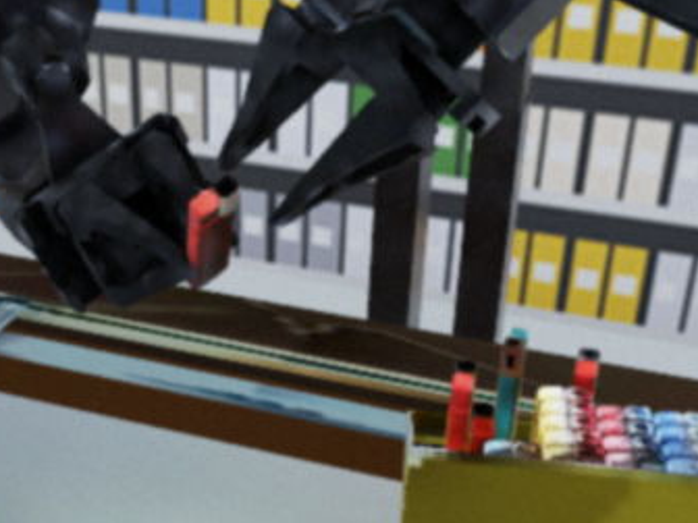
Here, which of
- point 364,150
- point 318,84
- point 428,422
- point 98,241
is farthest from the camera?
point 428,422

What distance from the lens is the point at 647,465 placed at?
44.5 cm

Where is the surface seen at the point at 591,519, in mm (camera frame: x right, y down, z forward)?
(98, 105, 456)

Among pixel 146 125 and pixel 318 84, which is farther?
pixel 146 125

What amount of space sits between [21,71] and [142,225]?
0.097 meters

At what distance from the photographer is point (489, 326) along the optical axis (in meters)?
1.163

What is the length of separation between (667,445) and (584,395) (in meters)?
0.044

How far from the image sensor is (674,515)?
0.451m

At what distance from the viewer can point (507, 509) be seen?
45.7 centimetres

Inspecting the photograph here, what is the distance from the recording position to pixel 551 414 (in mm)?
477

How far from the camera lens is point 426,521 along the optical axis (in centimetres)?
46.4

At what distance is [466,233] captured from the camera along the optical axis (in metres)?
1.124

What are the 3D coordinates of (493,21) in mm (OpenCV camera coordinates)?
(56, -93, 428)

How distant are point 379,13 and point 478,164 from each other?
70.7 cm

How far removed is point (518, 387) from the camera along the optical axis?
0.534 m

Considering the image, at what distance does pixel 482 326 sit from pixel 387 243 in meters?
0.134

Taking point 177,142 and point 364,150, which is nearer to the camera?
point 364,150
